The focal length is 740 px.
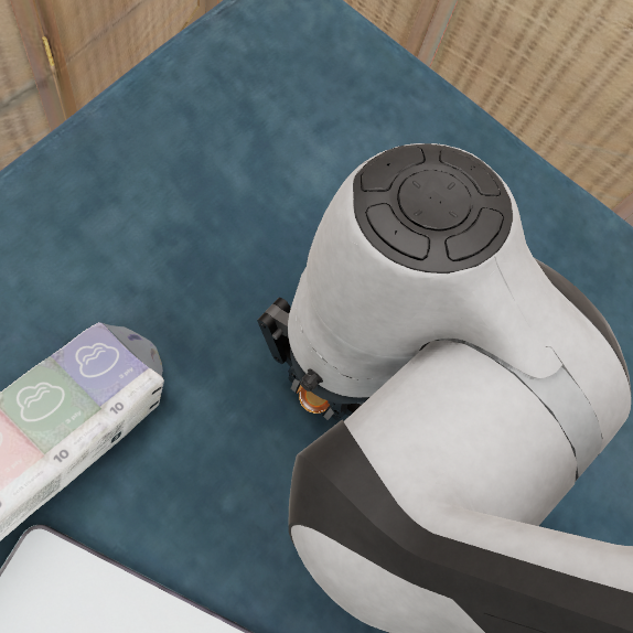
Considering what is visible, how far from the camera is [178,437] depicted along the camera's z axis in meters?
0.630

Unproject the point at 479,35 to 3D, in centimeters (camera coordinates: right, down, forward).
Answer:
(28.4, -49.0, 126.6)

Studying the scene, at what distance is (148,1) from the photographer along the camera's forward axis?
1.333 metres

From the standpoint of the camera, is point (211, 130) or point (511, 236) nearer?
point (511, 236)

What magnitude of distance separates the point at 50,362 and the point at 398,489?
0.365 meters

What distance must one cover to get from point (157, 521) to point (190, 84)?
0.420 metres

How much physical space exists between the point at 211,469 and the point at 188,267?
0.596ft

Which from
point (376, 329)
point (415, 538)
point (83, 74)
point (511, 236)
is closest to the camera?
point (415, 538)

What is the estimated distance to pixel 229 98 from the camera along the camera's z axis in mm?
747

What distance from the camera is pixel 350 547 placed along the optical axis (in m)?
0.298

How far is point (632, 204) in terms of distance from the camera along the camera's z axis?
4.506 ft

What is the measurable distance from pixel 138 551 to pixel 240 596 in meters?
0.087

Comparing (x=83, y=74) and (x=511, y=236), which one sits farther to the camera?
(x=83, y=74)

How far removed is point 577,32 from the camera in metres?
1.149

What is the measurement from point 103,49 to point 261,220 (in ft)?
2.359

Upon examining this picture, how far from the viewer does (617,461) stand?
68.4cm

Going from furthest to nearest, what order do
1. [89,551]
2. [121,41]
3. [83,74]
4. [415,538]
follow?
[121,41] > [83,74] > [89,551] > [415,538]

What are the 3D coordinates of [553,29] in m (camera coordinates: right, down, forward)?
(0.383, -0.465, 1.169)

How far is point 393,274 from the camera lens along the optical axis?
307 mm

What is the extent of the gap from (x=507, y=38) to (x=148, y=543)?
1.018 metres

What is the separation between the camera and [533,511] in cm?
32.1

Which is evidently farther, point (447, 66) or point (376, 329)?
point (447, 66)

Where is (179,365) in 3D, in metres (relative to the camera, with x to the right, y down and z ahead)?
(-0.118, 0.042, 0.650)
